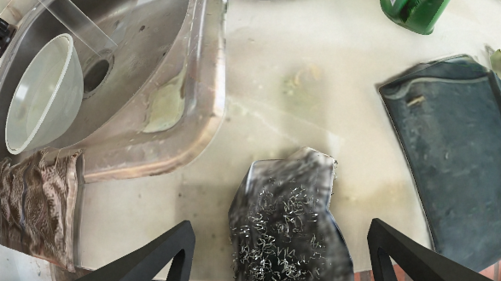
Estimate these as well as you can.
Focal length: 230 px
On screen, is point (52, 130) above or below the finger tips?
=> above
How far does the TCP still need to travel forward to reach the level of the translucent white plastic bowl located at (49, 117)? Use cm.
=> 14.1
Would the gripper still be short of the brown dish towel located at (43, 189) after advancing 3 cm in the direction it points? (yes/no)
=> no
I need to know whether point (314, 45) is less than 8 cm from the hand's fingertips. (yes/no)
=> no
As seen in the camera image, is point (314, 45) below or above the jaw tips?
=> above
